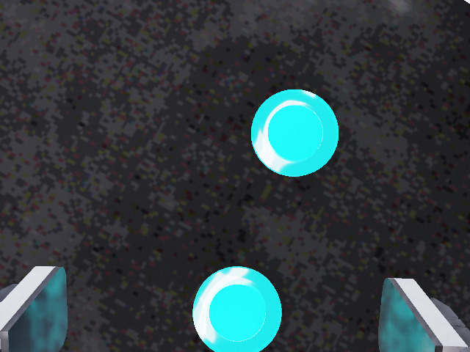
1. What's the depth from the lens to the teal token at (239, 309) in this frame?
6.7 in
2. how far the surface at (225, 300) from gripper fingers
0.8 in
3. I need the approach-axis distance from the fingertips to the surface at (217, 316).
0.6 in
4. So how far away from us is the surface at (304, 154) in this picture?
6.9 in
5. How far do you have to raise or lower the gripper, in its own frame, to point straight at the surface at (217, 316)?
down 0.6 in
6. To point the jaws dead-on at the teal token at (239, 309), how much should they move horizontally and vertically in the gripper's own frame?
right 0.2 in and down 0.5 in
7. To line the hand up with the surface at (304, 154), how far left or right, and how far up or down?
right 1.0 in and up 1.4 in
